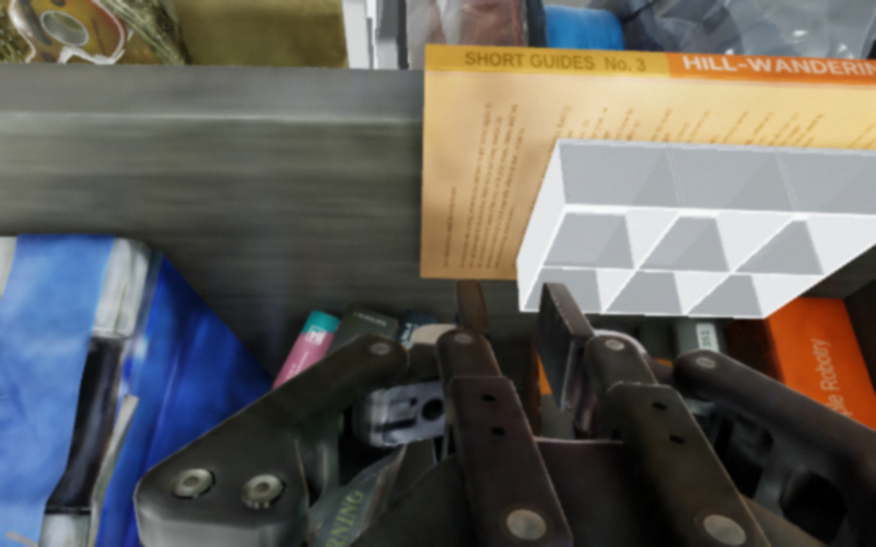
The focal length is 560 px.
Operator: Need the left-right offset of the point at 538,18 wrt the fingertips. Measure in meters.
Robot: right 0.051 meters
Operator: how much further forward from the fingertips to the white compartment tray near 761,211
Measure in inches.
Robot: about 0.9 inches
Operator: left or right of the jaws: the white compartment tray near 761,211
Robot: right
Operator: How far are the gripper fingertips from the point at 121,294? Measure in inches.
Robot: about 7.9 inches
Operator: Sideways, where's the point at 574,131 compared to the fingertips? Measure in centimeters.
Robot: right 2.7 centimeters
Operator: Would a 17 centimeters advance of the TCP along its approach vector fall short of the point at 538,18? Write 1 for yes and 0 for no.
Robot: 1
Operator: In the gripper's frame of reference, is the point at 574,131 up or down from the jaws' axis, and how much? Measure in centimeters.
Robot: up 4.8 centimeters
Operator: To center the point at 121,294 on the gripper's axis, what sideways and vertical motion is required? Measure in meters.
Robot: left 0.173 meters, then down 0.035 meters
